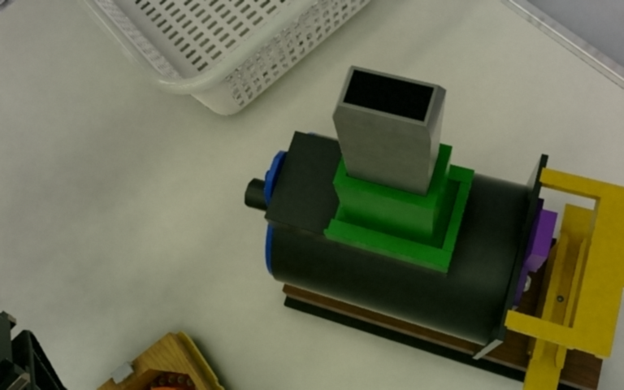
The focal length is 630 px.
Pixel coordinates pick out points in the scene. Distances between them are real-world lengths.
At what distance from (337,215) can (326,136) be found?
8.3 cm

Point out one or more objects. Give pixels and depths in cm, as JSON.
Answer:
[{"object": "flue", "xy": [385, 126], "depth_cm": 22.2}, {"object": "white plastic basket", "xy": [212, 92], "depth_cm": 52.8}, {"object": "black cylinder", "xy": [462, 314], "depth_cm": 36.1}]

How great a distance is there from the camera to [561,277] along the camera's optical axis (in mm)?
438

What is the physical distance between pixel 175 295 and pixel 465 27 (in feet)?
1.198

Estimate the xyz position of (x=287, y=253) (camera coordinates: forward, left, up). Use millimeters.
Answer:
(383, 15, -36)

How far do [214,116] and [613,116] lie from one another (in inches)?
14.21

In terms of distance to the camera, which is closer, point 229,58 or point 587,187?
point 587,187

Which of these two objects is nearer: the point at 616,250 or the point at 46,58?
the point at 616,250

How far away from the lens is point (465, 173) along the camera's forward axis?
33.9 cm

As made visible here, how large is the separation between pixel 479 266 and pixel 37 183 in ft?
1.473

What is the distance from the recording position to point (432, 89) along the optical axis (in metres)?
0.220

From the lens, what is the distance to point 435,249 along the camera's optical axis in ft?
1.077

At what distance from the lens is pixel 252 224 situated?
1.849 ft

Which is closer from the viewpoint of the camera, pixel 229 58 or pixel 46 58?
pixel 229 58

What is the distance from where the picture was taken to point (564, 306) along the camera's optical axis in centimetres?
43.2

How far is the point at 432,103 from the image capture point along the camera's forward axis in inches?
8.53

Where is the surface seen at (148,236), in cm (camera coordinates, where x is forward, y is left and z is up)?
(57.5, 15.0, -3.8)

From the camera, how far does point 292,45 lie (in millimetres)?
564
